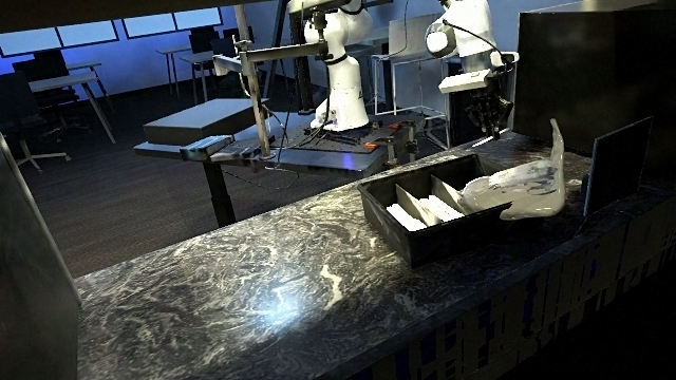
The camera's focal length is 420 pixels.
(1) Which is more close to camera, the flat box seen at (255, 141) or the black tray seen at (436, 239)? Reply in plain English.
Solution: Of the flat box seen at (255, 141) and the black tray seen at (436, 239), the lower depth value goes to the black tray.
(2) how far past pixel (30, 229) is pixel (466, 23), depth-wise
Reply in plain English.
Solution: Relative to pixel (30, 229), pixel (466, 23) is further back by 0.383 meters.
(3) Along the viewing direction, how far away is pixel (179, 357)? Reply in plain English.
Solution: In this image, the depth of pixel (179, 357) is roughly 0.614 meters.
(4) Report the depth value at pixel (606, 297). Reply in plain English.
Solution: The image puts pixel (606, 297) at a depth of 0.653 meters.
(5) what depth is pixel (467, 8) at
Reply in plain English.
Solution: The camera is separated from pixel (467, 8) by 0.985 meters.
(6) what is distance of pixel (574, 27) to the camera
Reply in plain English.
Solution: From the lens, pixel (574, 27) is about 0.987 meters away.
